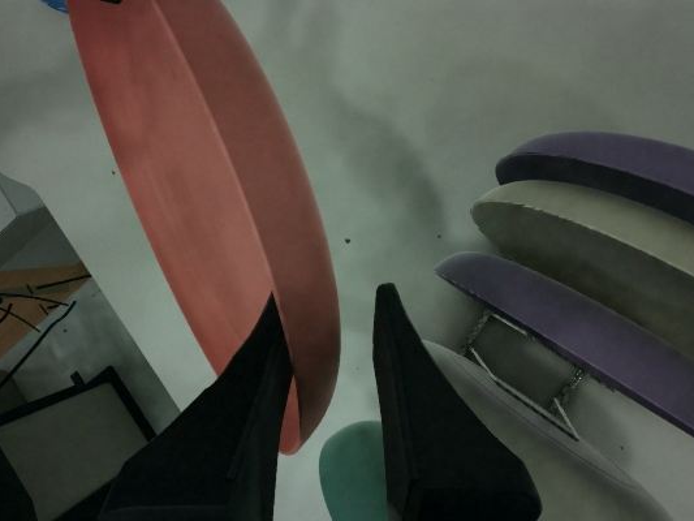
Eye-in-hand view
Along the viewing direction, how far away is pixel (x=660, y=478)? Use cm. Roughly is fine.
It's 36 centimeters away.
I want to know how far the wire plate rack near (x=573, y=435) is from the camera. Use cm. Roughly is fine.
I'd say 27 centimeters.
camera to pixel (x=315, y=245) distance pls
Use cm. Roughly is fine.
11 centimeters, roughly.
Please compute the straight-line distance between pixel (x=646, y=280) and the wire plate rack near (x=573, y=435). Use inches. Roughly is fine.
Approximately 4 inches.
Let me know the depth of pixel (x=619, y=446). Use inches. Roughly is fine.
About 14 inches.
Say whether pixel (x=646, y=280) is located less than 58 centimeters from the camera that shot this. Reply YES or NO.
YES
